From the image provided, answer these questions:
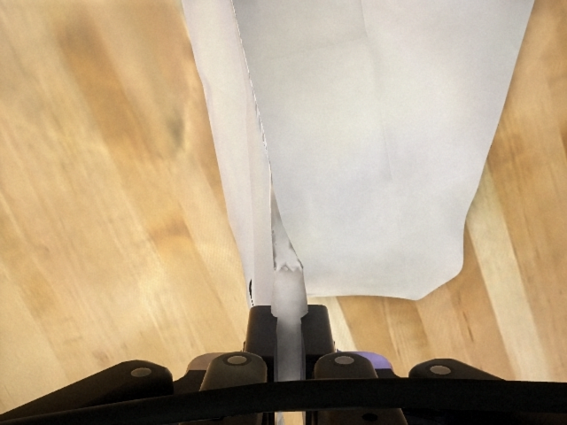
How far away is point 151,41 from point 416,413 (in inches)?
13.09

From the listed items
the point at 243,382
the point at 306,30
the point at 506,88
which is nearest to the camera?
the point at 243,382

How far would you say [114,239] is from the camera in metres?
0.429

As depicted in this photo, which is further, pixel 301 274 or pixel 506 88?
pixel 506 88

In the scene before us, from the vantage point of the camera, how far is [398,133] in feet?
1.330

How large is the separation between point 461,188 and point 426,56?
0.302 ft

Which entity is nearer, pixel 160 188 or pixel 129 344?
pixel 160 188

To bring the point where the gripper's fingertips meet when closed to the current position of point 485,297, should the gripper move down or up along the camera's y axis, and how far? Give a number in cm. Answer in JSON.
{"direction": "down", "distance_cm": 2.8}

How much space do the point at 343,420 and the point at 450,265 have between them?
1.188ft

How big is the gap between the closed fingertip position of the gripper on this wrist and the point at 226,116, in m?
0.162

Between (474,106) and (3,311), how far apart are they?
1.174ft

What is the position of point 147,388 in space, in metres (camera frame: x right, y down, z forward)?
(-0.025, 0.032, 0.113)

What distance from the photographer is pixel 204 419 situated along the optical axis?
0.079m

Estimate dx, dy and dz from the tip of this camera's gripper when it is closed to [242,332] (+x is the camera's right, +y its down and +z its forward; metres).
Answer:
(-0.032, 0.053, 0.283)

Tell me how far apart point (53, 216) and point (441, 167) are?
267 mm

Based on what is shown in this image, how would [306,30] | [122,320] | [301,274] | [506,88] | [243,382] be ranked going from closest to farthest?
1. [243,382]
2. [301,274]
3. [306,30]
4. [506,88]
5. [122,320]

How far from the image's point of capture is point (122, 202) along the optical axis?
0.422m

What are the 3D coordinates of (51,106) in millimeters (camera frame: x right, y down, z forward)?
(-152, -69, 402)

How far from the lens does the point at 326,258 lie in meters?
0.420

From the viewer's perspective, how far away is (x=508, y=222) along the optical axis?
0.437 meters

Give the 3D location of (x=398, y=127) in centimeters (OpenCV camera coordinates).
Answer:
(7.6, -5.6, 40.5)

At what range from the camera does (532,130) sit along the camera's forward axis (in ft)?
1.373

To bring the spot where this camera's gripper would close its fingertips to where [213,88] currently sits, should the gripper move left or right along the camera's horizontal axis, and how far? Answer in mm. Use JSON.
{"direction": "left", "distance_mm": 39}

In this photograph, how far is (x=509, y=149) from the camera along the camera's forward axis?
0.422 meters

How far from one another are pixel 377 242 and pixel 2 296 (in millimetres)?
269

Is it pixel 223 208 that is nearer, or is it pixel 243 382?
pixel 243 382

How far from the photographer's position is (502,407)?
0.264 feet
